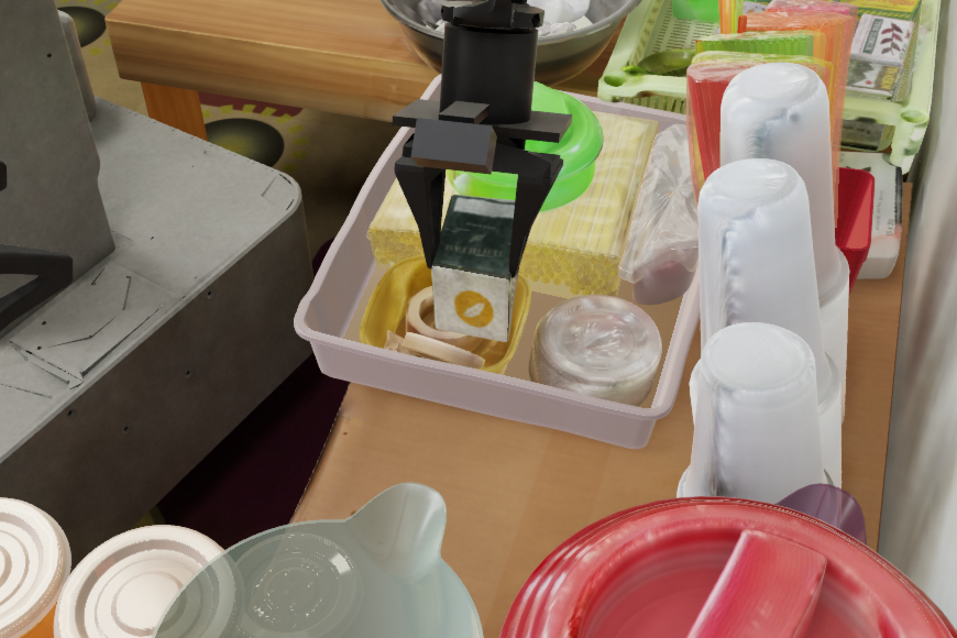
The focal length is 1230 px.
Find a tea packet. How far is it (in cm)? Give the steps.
Location: (461, 283)
Edge pixels: (465, 334), (485, 198)
Apparent span = √((485 − 465)² + (334 − 198)²) = 137 px
True span ≈ 9.4 cm
Depth = focal length × true span ÷ apparent span = 1230 × 9.4 ÷ 137 = 84.4 cm
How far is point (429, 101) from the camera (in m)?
0.80
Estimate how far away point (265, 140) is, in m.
1.69
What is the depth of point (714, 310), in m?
0.72
